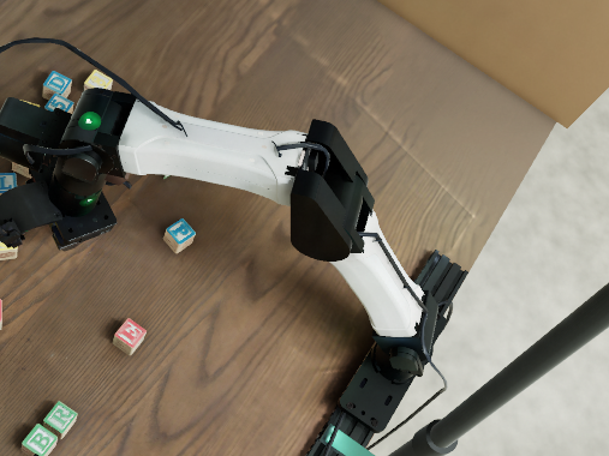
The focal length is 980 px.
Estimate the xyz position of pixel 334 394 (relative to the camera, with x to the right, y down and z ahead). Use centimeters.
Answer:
(4.1, 22.4, 132.0)

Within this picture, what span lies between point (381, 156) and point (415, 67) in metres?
0.194

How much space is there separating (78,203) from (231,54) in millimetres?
508

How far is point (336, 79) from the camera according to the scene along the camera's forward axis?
155.6 cm

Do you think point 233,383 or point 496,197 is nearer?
point 233,383

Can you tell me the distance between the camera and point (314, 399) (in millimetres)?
1309

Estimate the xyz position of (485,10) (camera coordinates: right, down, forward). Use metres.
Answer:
(0.287, -0.344, 1.538)

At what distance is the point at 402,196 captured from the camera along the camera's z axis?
1.493 m

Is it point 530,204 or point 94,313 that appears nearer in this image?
point 94,313

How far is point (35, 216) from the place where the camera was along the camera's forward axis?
1.100 meters

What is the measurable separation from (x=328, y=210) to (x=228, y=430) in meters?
0.427

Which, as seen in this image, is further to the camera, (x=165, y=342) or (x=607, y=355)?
(x=607, y=355)

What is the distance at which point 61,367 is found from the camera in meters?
1.234

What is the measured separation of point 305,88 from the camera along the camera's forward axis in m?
1.532

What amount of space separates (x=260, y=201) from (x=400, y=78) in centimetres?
34.9

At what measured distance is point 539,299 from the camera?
7.805 ft

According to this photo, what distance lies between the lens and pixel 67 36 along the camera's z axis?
4.762 ft

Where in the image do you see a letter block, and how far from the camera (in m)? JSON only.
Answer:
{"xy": [53, 421], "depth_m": 1.174}
